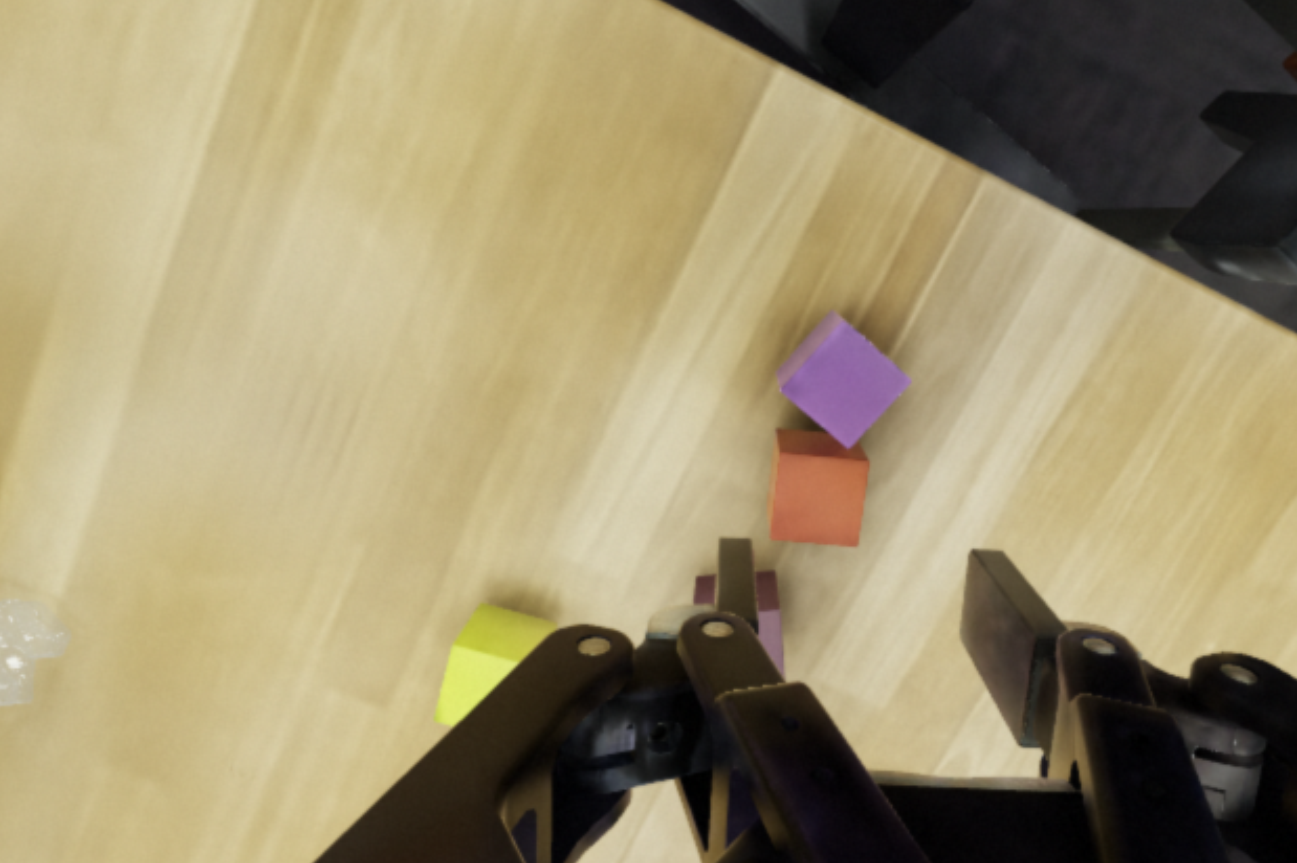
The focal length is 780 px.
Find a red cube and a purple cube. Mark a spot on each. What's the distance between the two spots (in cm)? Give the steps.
Red cube: pixel (824, 512), depth ≈ 21.5 cm
Purple cube: pixel (862, 388), depth ≈ 20.8 cm
Offset across the image ≈ 3.5 cm
Depth offset = 21.5 - 20.8 = 0.7 cm
Total distance = sqrt(offset across the image^2 + depth offset^2) = sqrt(3.5^2 + 0.7^2) = 3.6 cm
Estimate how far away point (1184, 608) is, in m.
0.25
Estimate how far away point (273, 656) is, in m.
0.25
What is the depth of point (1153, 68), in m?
0.91
